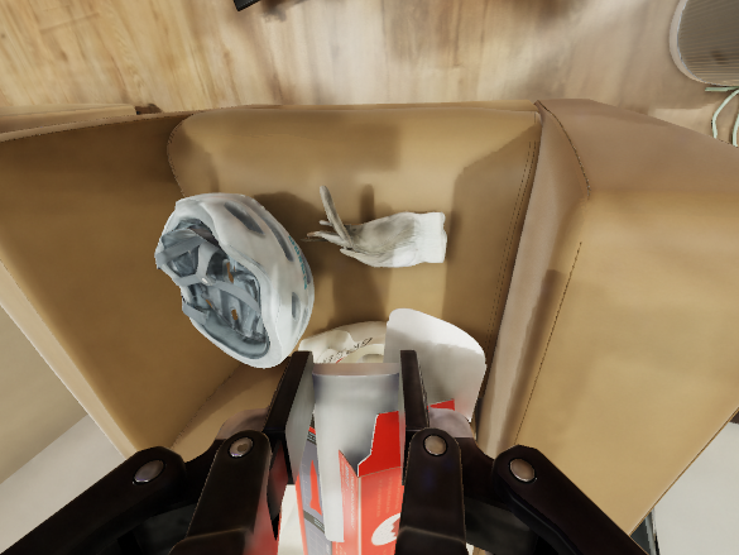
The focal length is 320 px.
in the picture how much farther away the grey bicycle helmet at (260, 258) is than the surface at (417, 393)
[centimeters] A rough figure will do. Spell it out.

twenty-eight centimetres

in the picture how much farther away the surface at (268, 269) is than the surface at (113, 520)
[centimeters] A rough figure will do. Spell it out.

thirty-two centimetres

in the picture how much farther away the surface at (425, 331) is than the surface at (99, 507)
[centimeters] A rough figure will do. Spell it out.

six centimetres

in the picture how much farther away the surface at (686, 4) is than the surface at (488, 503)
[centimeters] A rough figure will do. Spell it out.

forty-three centimetres

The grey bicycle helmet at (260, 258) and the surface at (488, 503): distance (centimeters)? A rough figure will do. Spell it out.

thirty-five centimetres

